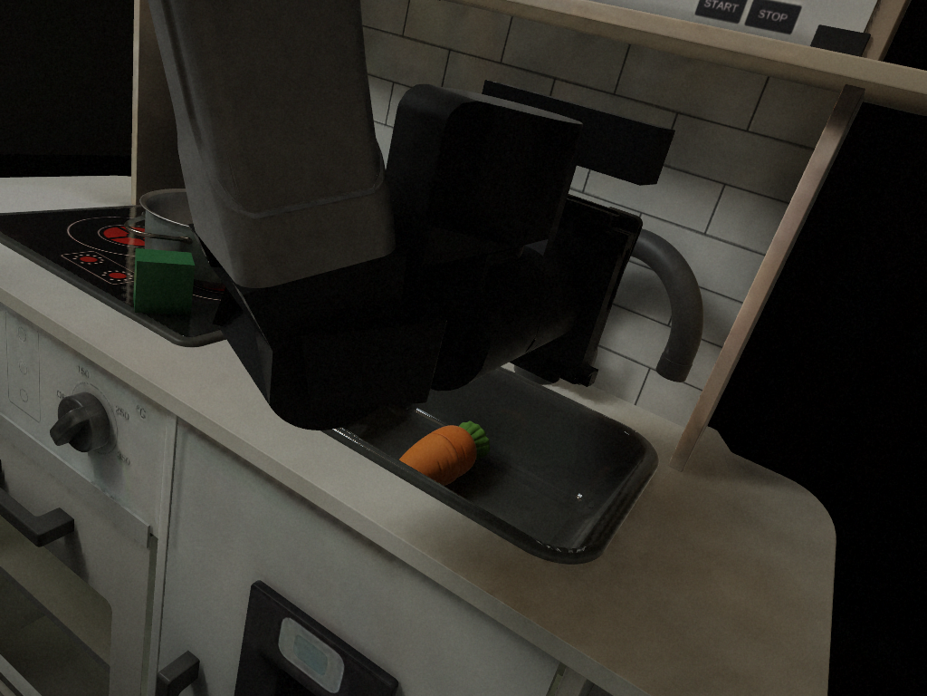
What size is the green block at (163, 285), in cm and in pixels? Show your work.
Actual span ≈ 4.6 cm
Opposite edges: (162, 313), (165, 250)
Apparent span = sqrt((165 - 162)^2 + (313 - 250)^2) = 63 px
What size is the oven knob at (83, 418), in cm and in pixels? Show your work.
Actual span ≈ 4.1 cm
Opposite edges: (75, 449), (90, 393)
Apparent span = sqrt((90 - 75)^2 + (449 - 393)^2) = 58 px
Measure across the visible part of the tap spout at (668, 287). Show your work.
Actual span ≈ 9.7 cm
Opposite edges: (657, 234), (687, 375)
Apparent span = sqrt((687 - 657)^2 + (375 - 234)^2) = 144 px
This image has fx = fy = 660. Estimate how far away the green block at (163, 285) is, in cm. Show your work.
Distance from the camera = focal length * actual span / apparent span = 660 * 4.6 / 63 = 48.2 cm
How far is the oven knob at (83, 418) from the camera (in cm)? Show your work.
Distance from the camera = focal length * actual span / apparent span = 660 * 4.1 / 58 = 46.7 cm
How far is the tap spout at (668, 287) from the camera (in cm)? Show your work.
Distance from the camera = focal length * actual span / apparent span = 660 * 9.7 / 144 = 44.5 cm
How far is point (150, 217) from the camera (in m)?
0.52
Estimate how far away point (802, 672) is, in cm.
30.8
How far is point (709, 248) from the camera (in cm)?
47.8
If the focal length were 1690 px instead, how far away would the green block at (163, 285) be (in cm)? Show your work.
Distance from the camera = focal length * actual span / apparent span = 1690 * 4.6 / 63 = 123.4 cm
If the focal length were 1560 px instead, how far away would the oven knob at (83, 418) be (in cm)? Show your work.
Distance from the camera = focal length * actual span / apparent span = 1560 * 4.1 / 58 = 110.3 cm
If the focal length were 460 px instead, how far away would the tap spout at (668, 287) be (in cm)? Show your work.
Distance from the camera = focal length * actual span / apparent span = 460 * 9.7 / 144 = 31.0 cm
